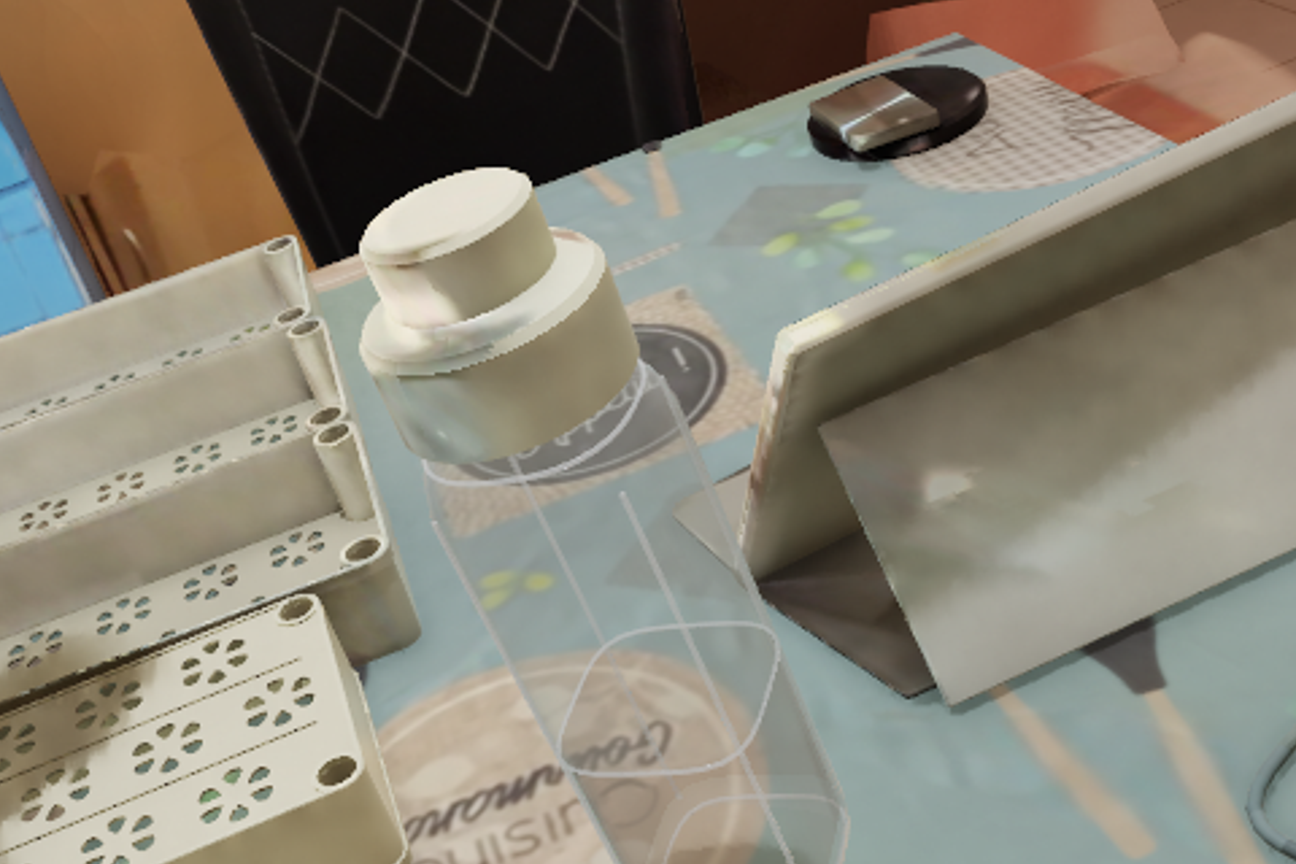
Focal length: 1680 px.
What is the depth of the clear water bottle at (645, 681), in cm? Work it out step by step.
Real span ≈ 7.7 cm
Edges: (542, 731), (771, 623)
Apparent span = sqrt((771 - 542)^2 + (731 - 623)^2) = 253 px
Distance = focal length * real span / apparent span = 1680 * 7.7 / 253 = 51.1 cm
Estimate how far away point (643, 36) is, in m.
1.400
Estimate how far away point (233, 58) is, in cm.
137.3
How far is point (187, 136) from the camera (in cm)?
195.4
